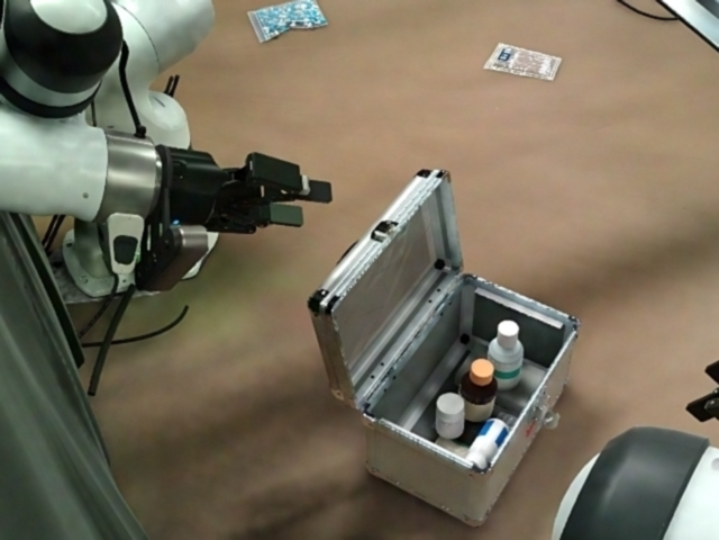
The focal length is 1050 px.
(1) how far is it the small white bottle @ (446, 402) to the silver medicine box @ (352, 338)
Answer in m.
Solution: About 0.16 m
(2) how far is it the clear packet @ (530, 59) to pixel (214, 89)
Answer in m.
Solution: About 0.54 m
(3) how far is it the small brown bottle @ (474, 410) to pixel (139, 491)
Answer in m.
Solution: About 0.41 m
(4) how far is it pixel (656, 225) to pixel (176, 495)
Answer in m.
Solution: About 0.78 m
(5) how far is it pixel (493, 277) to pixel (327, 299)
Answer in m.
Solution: About 0.45 m
